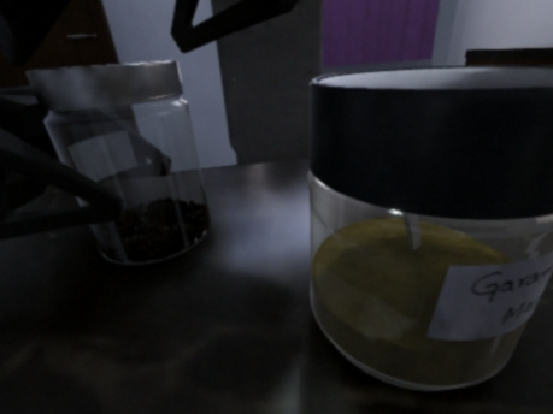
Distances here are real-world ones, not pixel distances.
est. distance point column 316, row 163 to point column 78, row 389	13.0cm.
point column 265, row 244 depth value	20.5cm.
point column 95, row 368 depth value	12.8cm.
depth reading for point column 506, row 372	11.5cm.
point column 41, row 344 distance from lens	14.1cm.
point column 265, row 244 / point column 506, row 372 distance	13.9cm.
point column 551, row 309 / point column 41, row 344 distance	24.4cm.
